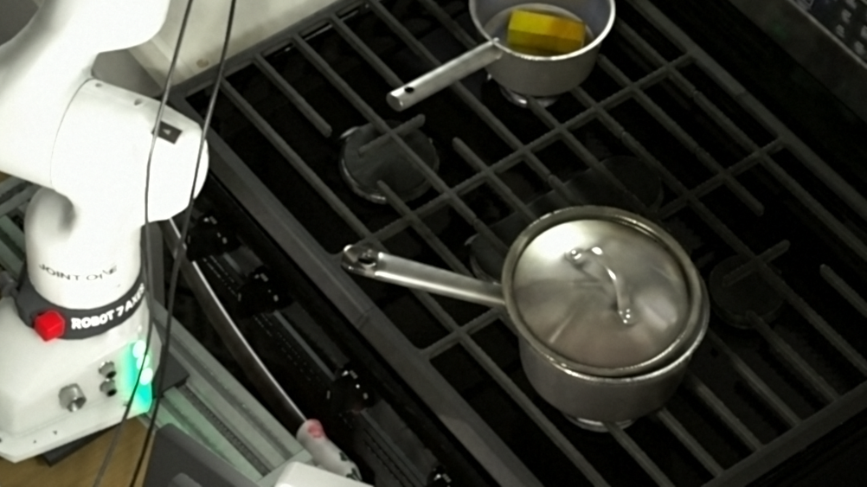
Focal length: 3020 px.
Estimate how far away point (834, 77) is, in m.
3.153
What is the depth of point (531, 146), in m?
3.215
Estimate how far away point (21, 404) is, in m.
2.936
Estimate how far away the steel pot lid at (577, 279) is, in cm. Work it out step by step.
Physical size: about 19.5 cm
Opposite edges: (512, 246), (691, 336)
Size in pixels = sqrt((691 - 512)^2 + (336 - 246)^2) = 200 px
Depth = focal length * physical size / size in pixels = 3020 * 19.5 / 200 = 294.4 cm
